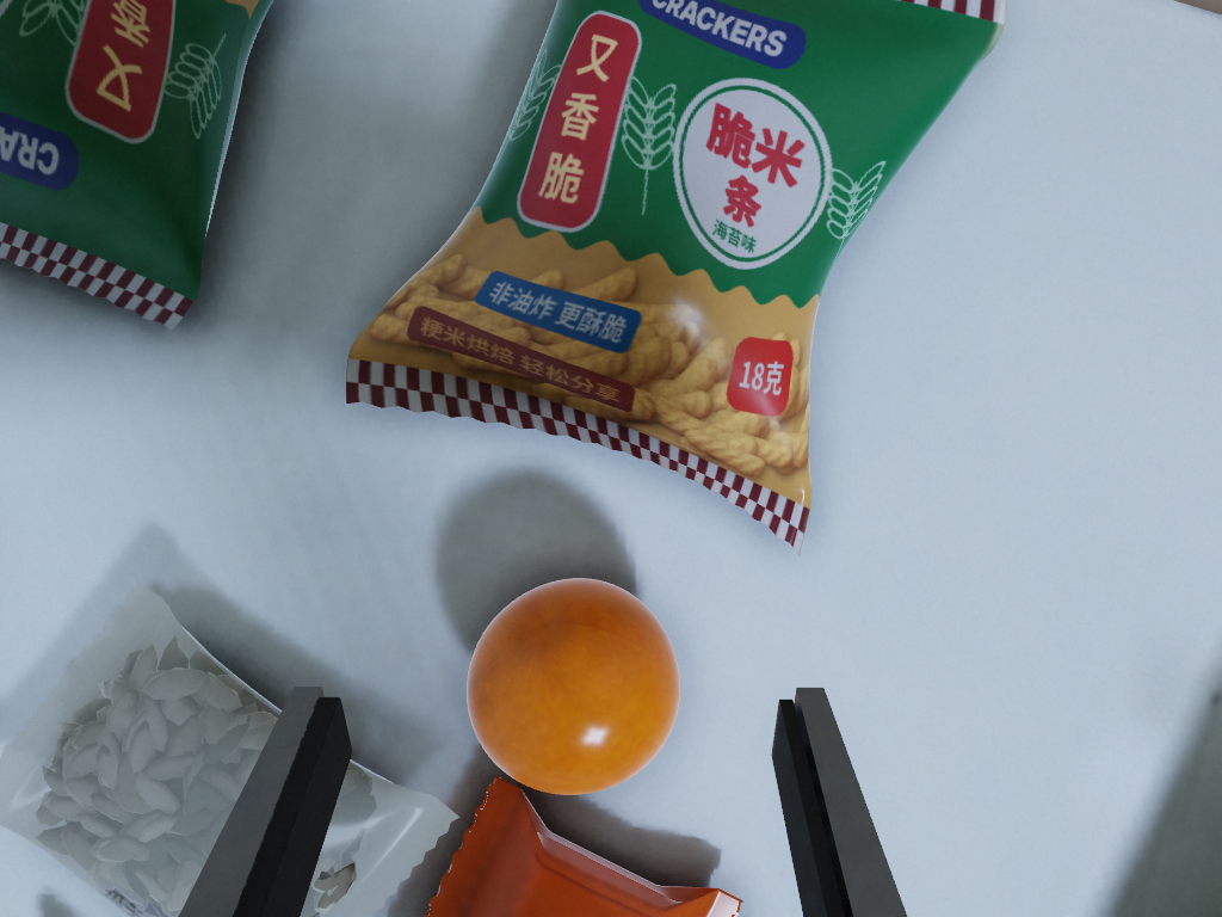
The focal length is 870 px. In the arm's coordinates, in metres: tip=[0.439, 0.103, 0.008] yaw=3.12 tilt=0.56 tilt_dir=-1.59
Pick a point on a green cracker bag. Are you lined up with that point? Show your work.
Green cracker bag: pixel (660, 143)
Going straight down, the gripper lands at: (571, 668)
Gap right in the picture ≈ 0.018 m
Gap up in the picture ≈ 0.102 m
Picture right, in the arm's axes = (cos(yaw), sin(yaw)) = (cos(3.12), sin(3.12)) = (-1.000, 0.022)
Picture up, in the arm's axes = (-sin(yaw), cos(yaw)) = (-0.022, -1.000)
Move = gap right · picture right + gap up · picture up = 0.018 · (-1.000, 0.022) + 0.102 · (-0.022, -1.000) = (-0.020, -0.102) m
Goal = tip + move = (0.439, 0.103) + (-0.020, -0.102) = (0.419, 0.001) m
Length of the move = √((-0.020)² + (-0.102)²) = 0.104 m
Lined up (within 0.02 m)? 0.104 ≥ 0.02, so no
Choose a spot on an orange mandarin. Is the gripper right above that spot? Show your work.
Orange mandarin: pixel (604, 668)
Going straight down, the gripper lands at: (571, 668)
Gap right in the picture ≈ 0.006 m
Gap up in the picture ≈ 0.000 m
Picture right, in the arm's axes = (cos(yaw), sin(yaw)) = (cos(3.12), sin(3.12)) = (-1.000, 0.022)
Picture up, in the arm's axes = (-sin(yaw), cos(yaw)) = (-0.022, -1.000)
Move = gap right · picture right + gap up · picture up = 0.006 · (-1.000, 0.022) + 0.000 · (-0.022, -1.000) = (-0.006, 0.000) m
Goal = tip + move = (0.439, 0.103) + (-0.006, 0.000) = (0.433, 0.103) m
Length of the move = √((-0.006)² + 0.000²) = 0.006 m
Lined up (within 0.02 m)? 0.006 < 0.02, so yes
